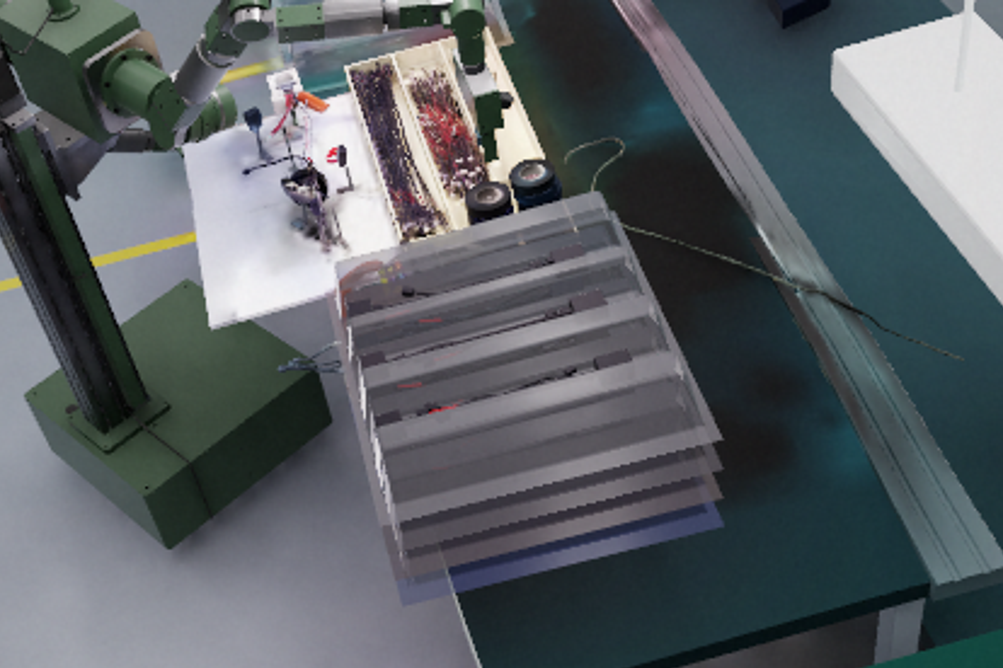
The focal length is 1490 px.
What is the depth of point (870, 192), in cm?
282.3
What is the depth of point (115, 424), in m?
3.362
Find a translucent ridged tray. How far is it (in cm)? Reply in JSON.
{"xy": [396, 456], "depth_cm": 203.2}
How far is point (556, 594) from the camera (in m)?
2.136
